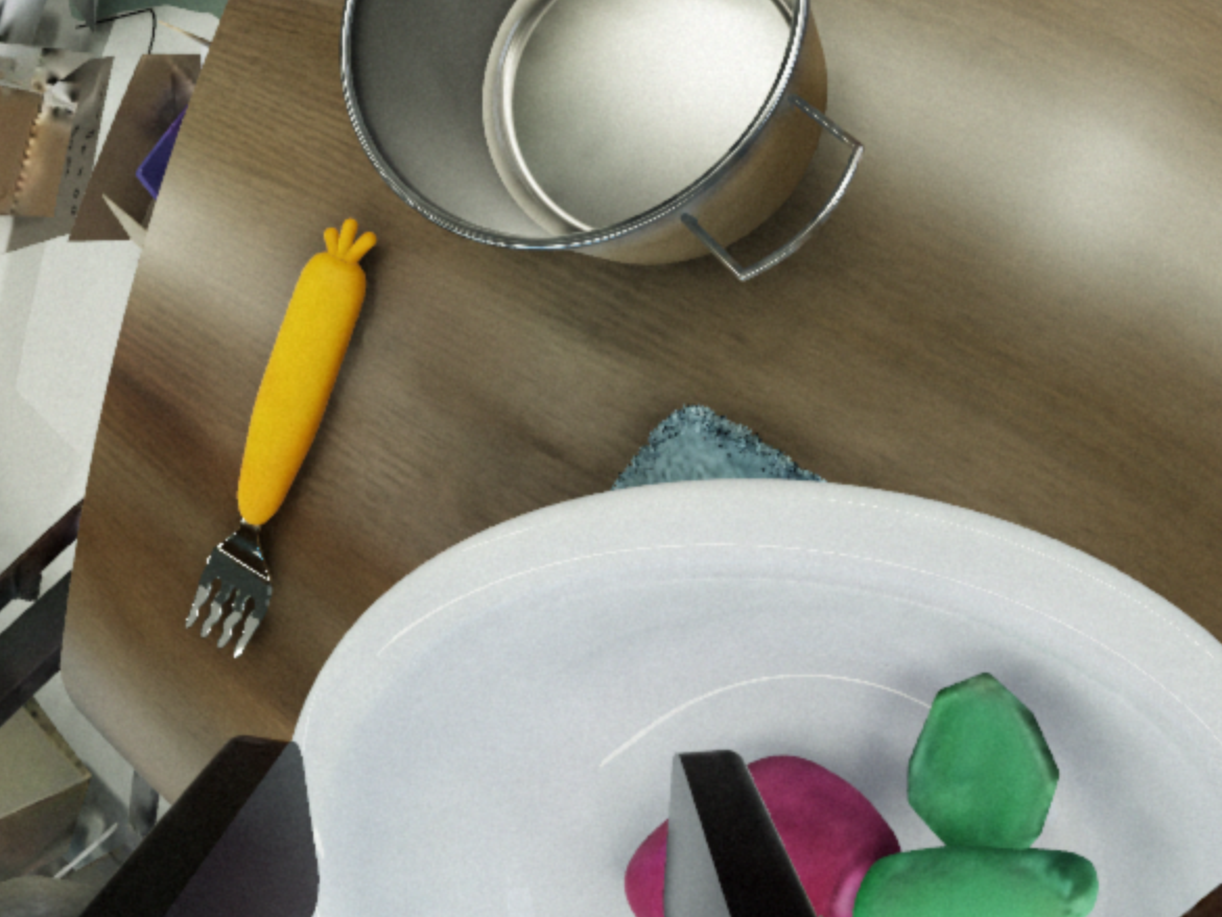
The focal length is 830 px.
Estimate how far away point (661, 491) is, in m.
0.111
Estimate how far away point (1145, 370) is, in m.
0.158
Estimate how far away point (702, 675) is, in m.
0.178
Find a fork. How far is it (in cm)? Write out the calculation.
Position in the image: (301, 351)
Endpoints: (250, 424), (311, 443)
Apparent size = √((311 - 250)² + (443 - 424)²) = 64 px
Actual size ≈ 1.9 cm
Depth = focal length · actual size / apparent size = 830 · 1.9 / 64 = 24.6 cm
